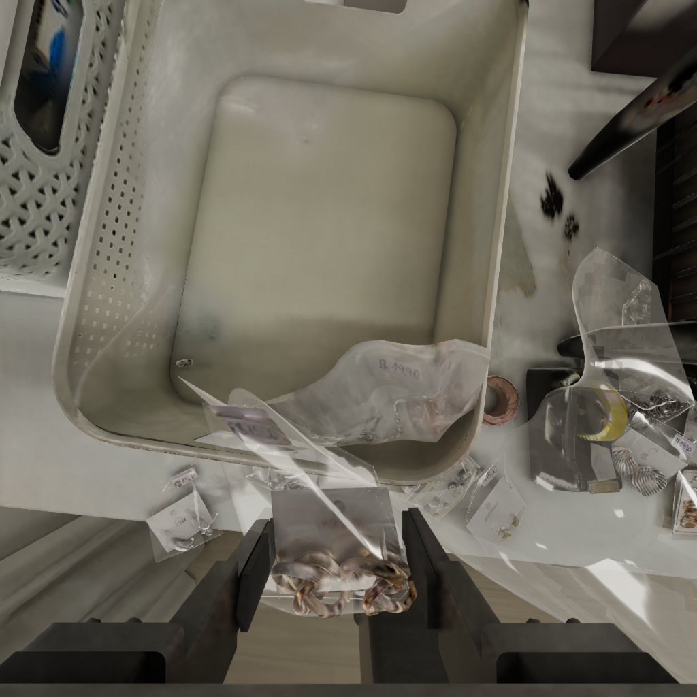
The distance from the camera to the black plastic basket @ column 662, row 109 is 22 centimeters.
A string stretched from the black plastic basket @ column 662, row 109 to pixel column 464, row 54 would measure 16 centimeters.
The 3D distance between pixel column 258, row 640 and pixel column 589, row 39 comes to 202 centimeters.
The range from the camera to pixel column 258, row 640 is 135 centimeters.
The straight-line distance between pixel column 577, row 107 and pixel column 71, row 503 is 65 centimeters.
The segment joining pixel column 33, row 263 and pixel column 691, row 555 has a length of 59 centimeters.
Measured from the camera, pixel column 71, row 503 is 29 centimeters away.
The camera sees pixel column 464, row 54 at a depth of 27 centimeters.
